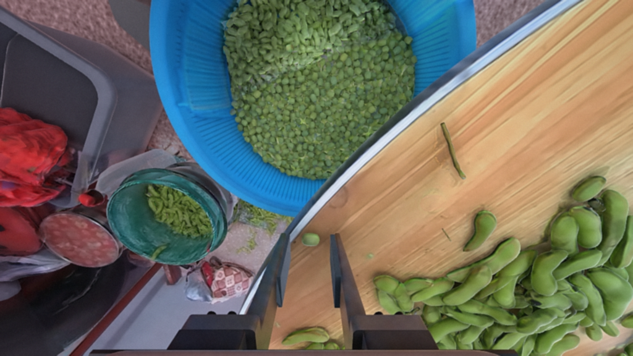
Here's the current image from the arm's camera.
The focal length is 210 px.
Q1. What depth would a depth sensor at the camera report for the spot at <362, 102>?
A1. 0.375 metres

Q2. I need to know: is the green edamame pod @ <475, 285> nearer the camera than the round mottled red lid @ <78, 240> is? (Y/N)
A2. Y

Q3. Say how far the round mottled red lid @ <78, 240> is from the spot at <68, 57>.
A3. 0.616 metres

Q4. Depth-wise, which is further back, the spot at <219, 75> or the reddish-brown bar @ <94, 334>?
A4. the reddish-brown bar @ <94, 334>

